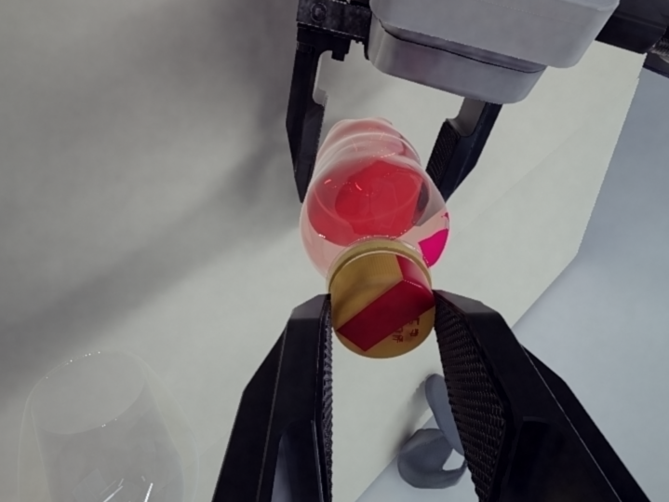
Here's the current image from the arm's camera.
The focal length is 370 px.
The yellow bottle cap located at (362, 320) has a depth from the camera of 0.099 m.
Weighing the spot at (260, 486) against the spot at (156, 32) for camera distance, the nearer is the spot at (260, 486).
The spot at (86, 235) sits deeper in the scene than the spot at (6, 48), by 0.041 m.
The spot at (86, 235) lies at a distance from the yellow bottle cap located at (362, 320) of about 0.140 m.
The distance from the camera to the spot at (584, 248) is 0.890 m.
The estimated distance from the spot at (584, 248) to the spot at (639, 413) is 0.397 m.
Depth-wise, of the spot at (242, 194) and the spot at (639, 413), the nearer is the spot at (242, 194).
